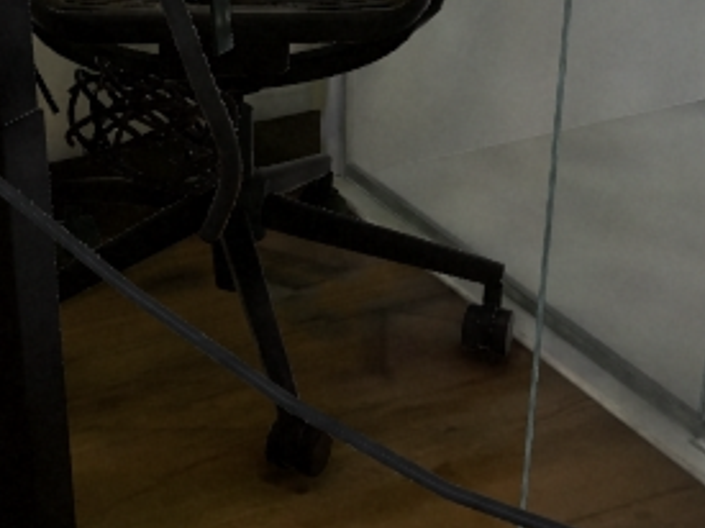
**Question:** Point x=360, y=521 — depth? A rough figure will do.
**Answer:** 140 cm.

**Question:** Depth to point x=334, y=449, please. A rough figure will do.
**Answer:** 150 cm.

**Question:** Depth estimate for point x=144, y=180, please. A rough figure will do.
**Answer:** 97 cm.

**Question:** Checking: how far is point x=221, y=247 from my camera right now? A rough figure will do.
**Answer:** 164 cm.

